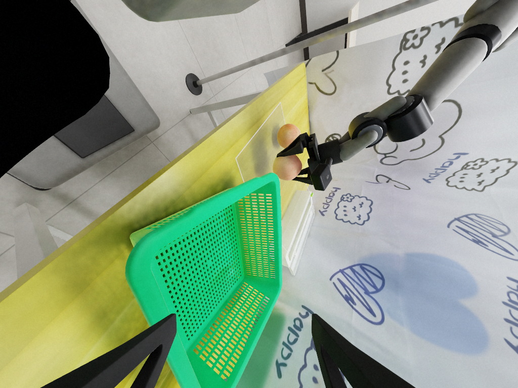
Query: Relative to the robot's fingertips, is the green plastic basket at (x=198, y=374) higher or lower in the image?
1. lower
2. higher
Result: 1. lower
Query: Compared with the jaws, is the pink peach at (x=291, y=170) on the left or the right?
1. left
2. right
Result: 2. right
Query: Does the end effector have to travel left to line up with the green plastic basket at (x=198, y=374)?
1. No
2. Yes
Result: 2. Yes
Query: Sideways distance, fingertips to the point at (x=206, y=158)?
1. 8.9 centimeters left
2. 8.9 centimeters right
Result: 1. 8.9 centimeters left
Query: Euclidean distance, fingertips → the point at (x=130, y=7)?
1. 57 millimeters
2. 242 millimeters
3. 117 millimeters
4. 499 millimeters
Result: 2. 242 millimeters
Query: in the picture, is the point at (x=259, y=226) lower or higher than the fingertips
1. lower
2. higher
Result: 2. higher
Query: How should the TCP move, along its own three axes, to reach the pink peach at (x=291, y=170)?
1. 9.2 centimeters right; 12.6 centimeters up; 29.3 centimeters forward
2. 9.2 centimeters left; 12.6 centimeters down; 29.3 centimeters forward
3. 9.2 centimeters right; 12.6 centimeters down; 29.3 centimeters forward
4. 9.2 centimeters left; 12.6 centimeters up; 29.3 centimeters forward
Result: 1. 9.2 centimeters right; 12.6 centimeters up; 29.3 centimeters forward
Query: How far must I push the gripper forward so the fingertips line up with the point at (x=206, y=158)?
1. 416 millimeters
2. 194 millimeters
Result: 2. 194 millimeters
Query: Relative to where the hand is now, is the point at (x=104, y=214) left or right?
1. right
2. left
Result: 2. left
